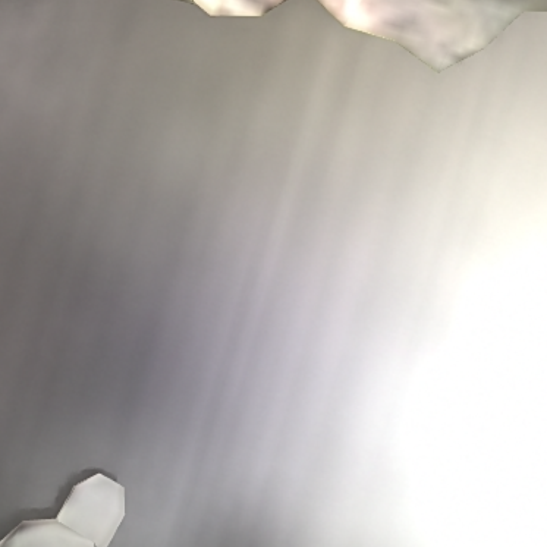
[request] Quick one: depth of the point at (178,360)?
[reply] 10.0 in
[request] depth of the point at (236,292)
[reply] 10.0 in
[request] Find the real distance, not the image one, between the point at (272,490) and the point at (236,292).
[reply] 1.7 in
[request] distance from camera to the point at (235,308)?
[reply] 10.0 in
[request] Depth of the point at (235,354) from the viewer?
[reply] 10.0 in
